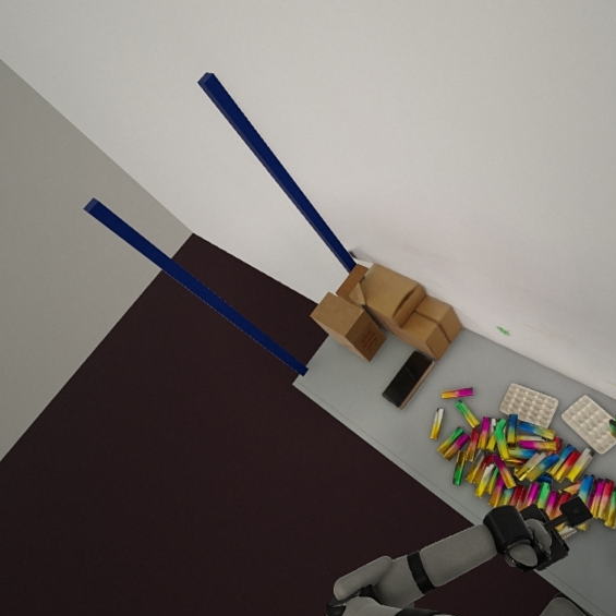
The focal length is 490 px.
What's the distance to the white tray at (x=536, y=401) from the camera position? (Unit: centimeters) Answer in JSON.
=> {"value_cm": 117}
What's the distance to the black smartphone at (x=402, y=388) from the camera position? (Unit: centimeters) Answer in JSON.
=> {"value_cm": 134}
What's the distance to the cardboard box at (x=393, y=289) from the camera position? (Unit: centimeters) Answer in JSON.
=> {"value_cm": 131}
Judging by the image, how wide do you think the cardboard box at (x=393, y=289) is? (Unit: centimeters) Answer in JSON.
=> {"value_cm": 18}
